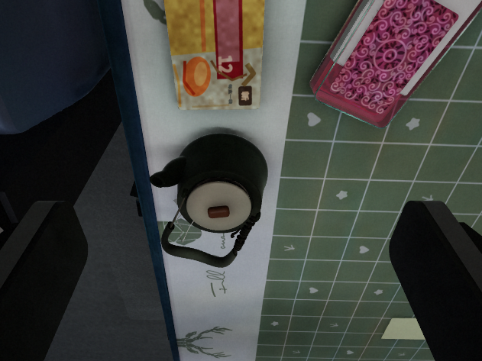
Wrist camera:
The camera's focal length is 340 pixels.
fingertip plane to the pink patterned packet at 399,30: 20.3 centimetres
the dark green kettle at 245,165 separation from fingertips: 21.6 centimetres
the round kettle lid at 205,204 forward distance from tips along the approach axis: 16.0 centimetres
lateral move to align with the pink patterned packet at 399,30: Right 12.3 centimetres
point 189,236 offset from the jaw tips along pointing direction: 23.3 centimetres
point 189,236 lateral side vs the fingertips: Left
